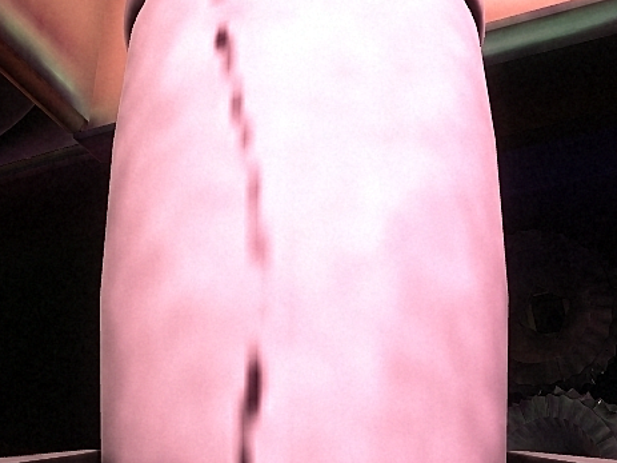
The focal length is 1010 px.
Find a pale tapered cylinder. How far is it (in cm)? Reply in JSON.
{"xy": [353, 424], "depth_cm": 8.8}
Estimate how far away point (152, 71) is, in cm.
11.7
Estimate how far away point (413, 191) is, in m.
0.102
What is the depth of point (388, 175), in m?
0.102
